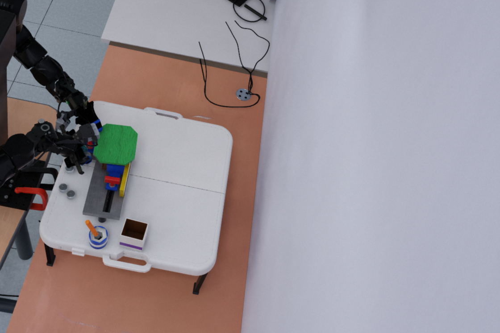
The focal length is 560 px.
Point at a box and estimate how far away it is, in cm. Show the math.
Pixel: (135, 242)
Edges: (129, 249), (137, 220)
Apparent size = sqrt((137 - 129)^2 + (249 - 220)^2) = 30 px
Actual size: about 9.0 cm
Depth = focal length * actual size / apparent size = 560 * 9.0 / 30 = 168.0 cm
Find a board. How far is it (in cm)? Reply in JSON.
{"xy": [110, 144], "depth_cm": 164.8}
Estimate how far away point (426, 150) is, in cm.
69.4
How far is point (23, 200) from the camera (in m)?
1.853
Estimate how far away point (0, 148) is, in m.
1.372
